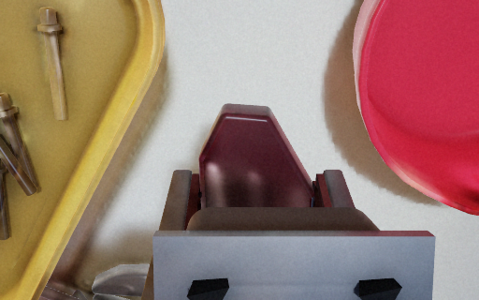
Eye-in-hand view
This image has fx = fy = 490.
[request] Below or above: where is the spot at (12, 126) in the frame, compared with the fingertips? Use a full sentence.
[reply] In the frame, the spot at (12, 126) is above the fingertips.
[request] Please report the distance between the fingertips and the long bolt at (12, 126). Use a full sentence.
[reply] From the end effector fingertips to the long bolt at (12, 126) it is 13.1cm.
